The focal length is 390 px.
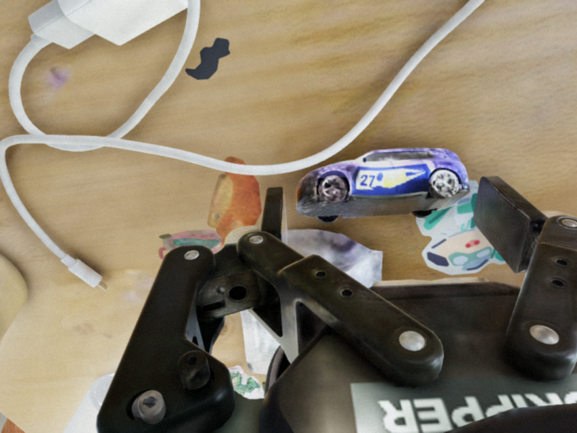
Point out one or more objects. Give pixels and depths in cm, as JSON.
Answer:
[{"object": "toy car", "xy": [419, 178], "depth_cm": 14.6}, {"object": "white charger cable", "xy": [291, 166], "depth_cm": 14.5}]

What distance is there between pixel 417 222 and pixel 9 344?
27.4 cm

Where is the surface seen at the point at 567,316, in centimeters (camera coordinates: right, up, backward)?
(5.6, -2.0, -7.6)

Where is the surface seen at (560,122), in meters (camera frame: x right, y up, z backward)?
(0.114, 0.039, -0.160)

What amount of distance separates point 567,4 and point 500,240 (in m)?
0.087

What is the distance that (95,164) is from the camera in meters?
0.184

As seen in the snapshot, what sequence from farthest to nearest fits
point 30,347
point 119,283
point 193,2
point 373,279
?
1. point 30,347
2. point 119,283
3. point 373,279
4. point 193,2

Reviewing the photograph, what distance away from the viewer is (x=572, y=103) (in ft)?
0.508

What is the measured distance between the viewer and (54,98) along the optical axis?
0.167 metres

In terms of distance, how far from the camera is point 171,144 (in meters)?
0.176

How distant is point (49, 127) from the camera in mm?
174

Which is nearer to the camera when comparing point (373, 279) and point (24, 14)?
point (24, 14)

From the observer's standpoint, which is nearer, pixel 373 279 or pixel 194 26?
pixel 194 26

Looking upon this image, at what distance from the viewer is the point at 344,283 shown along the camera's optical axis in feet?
0.293

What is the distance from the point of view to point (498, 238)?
14.3 centimetres

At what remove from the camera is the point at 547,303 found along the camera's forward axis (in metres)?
0.080

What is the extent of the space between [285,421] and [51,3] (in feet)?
0.443

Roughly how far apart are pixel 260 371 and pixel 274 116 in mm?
168
